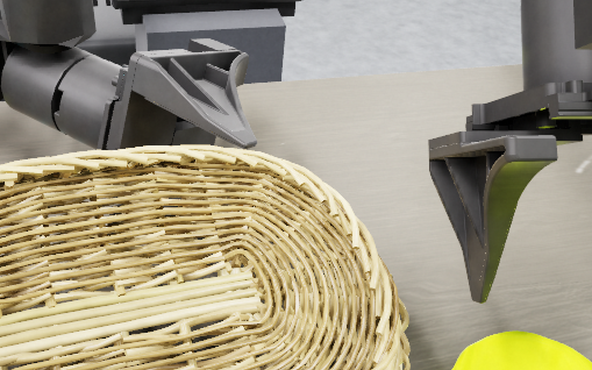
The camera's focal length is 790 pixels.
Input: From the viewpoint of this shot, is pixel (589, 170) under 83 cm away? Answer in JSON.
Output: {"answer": true}
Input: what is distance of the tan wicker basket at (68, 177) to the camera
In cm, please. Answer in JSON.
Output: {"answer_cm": 39.0}
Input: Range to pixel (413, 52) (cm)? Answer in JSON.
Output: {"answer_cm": 230.3}
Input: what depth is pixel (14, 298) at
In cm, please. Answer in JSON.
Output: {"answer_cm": 34.3}
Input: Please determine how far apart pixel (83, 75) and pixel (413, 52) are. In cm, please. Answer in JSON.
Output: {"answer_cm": 189.4}
